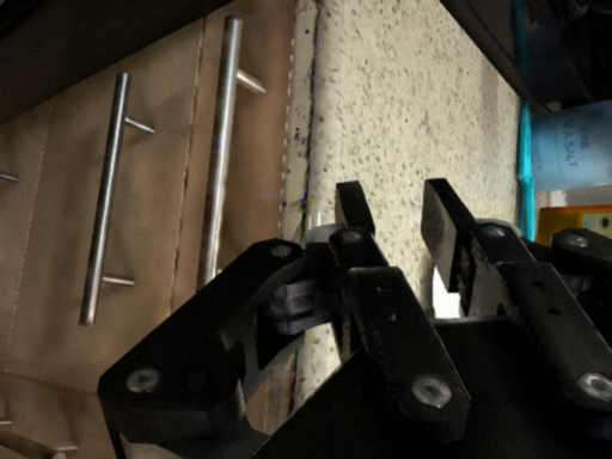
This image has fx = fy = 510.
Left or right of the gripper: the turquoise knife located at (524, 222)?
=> Right, I think.
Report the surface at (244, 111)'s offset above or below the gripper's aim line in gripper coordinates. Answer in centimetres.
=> In the gripper's frame, the vertical correction needed to align with the surface at (244, 111) is 2.2 cm down.
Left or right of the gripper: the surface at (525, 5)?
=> Right, I think.
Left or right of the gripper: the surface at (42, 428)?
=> Left, I think.
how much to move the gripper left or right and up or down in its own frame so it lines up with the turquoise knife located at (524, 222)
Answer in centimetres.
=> Shift 18.5 cm to the right and 14.4 cm down.
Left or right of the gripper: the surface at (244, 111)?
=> Left, I think.
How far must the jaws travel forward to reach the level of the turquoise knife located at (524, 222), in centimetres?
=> Estimated 26.2 cm.
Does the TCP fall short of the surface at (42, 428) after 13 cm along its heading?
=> Yes.
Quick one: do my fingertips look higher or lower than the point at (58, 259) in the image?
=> In the image, the fingertips appear higher than the point at (58, 259).
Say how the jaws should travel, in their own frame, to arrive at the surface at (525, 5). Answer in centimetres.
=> The fingertips will meet the surface at (525, 5) after a gripper-frame move of 15.0 cm to the right, 4.4 cm up and 26.8 cm forward.
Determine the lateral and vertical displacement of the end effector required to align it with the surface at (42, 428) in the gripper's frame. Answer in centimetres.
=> Aligning the claw with the surface at (42, 428) in gripper coordinates takes 26.1 cm to the left and 29.8 cm down.
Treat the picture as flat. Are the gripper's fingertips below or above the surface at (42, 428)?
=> In the picture, the gripper's fingertips are above the surface at (42, 428).
